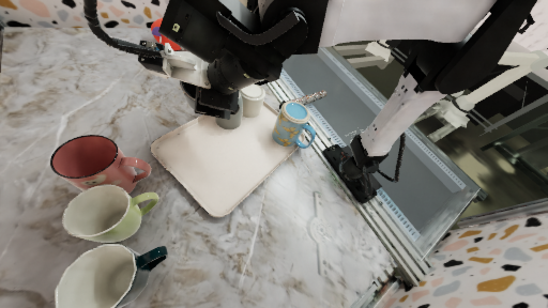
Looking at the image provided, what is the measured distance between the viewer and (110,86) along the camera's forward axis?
54.7 cm

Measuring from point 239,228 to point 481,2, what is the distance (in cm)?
49.6

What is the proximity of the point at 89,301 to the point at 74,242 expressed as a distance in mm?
132

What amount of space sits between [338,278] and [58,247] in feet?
1.804

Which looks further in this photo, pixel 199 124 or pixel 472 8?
pixel 199 124

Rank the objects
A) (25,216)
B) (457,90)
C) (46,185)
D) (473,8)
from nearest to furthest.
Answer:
(473,8)
(457,90)
(25,216)
(46,185)

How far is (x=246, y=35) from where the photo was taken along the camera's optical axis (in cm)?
19.0

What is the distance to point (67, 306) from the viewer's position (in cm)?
23.4

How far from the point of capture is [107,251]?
0.281 m

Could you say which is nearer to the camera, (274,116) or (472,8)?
(472,8)

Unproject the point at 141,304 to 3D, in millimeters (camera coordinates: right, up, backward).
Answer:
(-227, -258, -322)

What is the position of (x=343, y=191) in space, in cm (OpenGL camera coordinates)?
(20.4, -11.3, -55.5)

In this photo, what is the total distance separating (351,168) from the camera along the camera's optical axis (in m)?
0.539

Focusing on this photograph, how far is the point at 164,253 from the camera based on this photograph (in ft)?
0.954

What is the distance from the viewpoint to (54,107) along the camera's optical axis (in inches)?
18.47

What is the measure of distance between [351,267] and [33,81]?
937mm

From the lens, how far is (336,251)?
45.5 centimetres

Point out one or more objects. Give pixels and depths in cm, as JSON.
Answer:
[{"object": "cream tray", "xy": [227, 154], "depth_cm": 51.9}, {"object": "light green mug", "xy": [92, 221], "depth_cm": 33.4}, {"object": "blue mug", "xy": [299, 114], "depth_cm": 51.8}, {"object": "pink mug", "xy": [91, 152], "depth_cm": 36.4}, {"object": "dark teal mug", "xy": [109, 266], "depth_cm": 31.6}]
